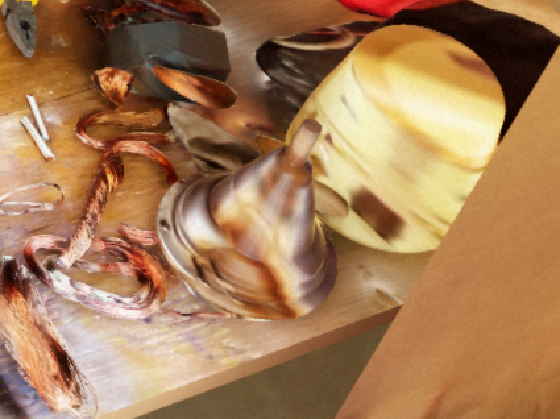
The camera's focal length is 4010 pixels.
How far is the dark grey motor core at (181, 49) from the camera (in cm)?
438.9
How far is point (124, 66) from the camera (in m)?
4.344
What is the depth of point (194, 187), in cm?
421.2
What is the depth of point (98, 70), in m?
4.333
